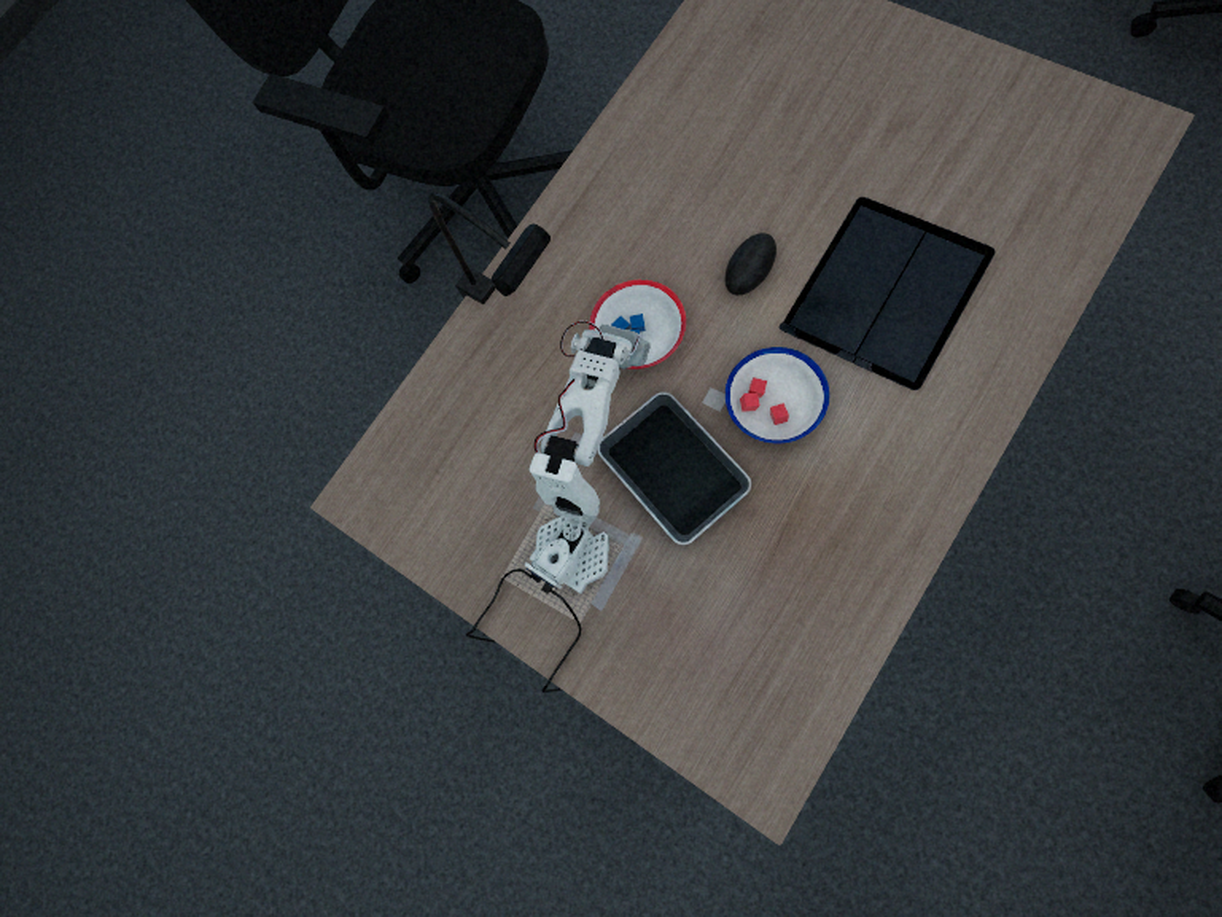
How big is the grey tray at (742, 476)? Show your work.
True size ≈ 19.3 cm
Edge pixels: (630, 415), (719, 518)
Apparent size = √((719 - 630)² + (518 - 415)²) = 136 px
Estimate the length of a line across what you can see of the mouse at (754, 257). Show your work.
True size ≈ 10.4 cm
Edge pixels: (731, 292), (770, 234)
Apparent size = √((770 - 731)² + (292 - 234)²) = 70 px
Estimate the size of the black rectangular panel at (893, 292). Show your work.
True size ≈ 21.4 cm
Edge pixels: (824, 254), (954, 326)
Apparent size = √((954 - 824)² + (326 - 254)²) = 149 px
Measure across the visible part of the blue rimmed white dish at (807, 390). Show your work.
True size ≈ 14.1 cm
Edge pixels: (725, 395), (828, 395)
Apparent size = 828 - 725 = 103 px
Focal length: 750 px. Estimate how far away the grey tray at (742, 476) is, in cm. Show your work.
Distance from the camera = focal length × true size / apparent size = 750 × 19.3 / 136 = 106.4 cm
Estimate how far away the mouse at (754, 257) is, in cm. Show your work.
Distance from the camera = focal length × true size / apparent size = 750 × 10.4 / 70 = 111.4 cm
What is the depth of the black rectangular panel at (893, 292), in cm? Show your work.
Distance from the camera = focal length × true size / apparent size = 750 × 21.4 / 149 = 107.7 cm
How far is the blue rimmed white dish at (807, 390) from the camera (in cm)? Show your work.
Distance from the camera = focal length × true size / apparent size = 750 × 14.1 / 103 = 102.7 cm
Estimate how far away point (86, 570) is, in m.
1.97
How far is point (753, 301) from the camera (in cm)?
112.1
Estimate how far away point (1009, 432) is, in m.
1.02
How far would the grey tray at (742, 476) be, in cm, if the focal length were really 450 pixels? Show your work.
Distance from the camera = focal length × true size / apparent size = 450 × 19.3 / 136 = 63.9 cm
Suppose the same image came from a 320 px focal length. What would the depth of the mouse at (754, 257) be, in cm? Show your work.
Distance from the camera = focal length × true size / apparent size = 320 × 10.4 / 70 = 47.5 cm
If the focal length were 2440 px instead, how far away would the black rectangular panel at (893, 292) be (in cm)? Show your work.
Distance from the camera = focal length × true size / apparent size = 2440 × 21.4 / 149 = 350.4 cm
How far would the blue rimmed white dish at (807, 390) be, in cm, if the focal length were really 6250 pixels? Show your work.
Distance from the camera = focal length × true size / apparent size = 6250 × 14.1 / 103 = 855.6 cm
